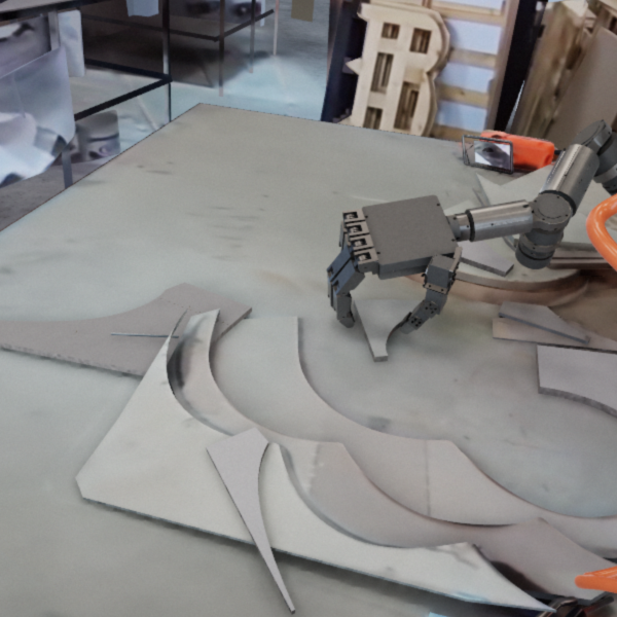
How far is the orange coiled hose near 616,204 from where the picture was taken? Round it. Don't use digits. forty-six centimetres
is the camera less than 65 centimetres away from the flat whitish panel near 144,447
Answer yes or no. no
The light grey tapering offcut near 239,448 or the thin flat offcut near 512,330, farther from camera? the thin flat offcut
